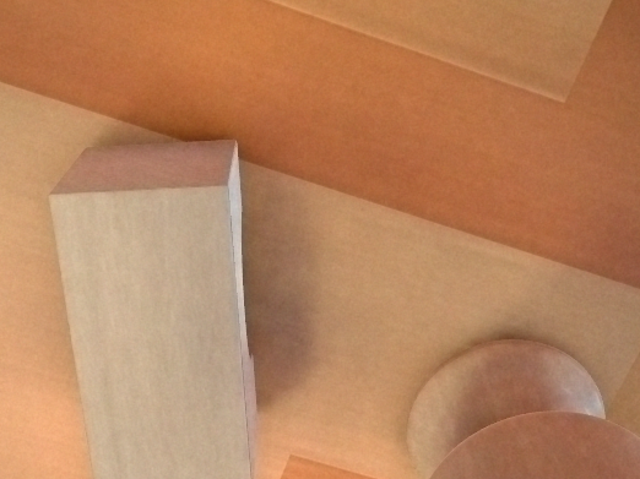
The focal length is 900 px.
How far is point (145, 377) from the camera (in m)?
0.154
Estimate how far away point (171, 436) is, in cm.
15.8
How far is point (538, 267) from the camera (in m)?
0.178
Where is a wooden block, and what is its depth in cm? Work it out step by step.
Location: (155, 257)
Endpoints: (69, 332), (245, 319)
Size in the image = √((245 − 69)² + (332 − 319)²) = 176 px
True size ≈ 2.9 cm
Depth = focal length × true size ÷ size in the image = 900 × 2.9 ÷ 176 = 14.8 cm
